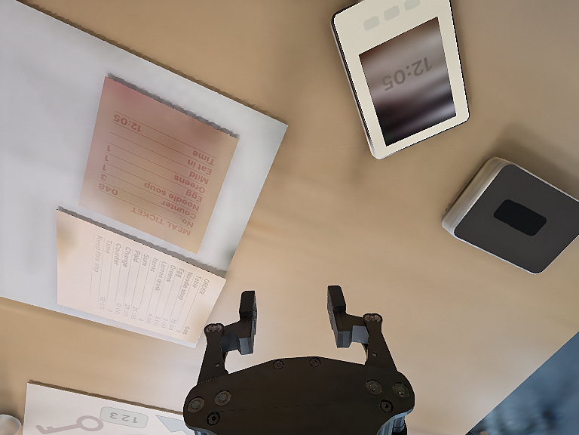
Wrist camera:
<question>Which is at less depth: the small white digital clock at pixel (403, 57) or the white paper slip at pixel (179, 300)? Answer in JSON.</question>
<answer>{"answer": "small white digital clock"}</answer>
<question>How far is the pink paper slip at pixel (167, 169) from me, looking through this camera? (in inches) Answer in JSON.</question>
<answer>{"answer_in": 7.7}</answer>
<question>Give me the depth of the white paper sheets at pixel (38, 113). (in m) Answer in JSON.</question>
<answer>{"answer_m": 0.180}</answer>
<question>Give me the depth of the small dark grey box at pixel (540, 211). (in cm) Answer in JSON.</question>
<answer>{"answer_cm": 20.5}</answer>
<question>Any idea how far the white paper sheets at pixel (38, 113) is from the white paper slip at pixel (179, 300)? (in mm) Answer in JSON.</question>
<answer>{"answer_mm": 155}</answer>
